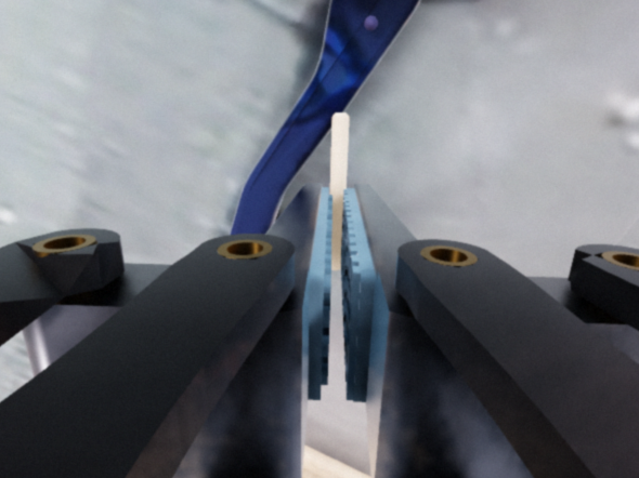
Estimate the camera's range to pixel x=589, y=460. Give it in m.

0.018 meters

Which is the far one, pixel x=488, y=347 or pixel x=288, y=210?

Pixel x=288, y=210

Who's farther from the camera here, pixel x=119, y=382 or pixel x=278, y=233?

Pixel x=278, y=233

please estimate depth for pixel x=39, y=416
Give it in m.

0.020 meters

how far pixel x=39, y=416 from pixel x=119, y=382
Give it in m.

0.004 meters

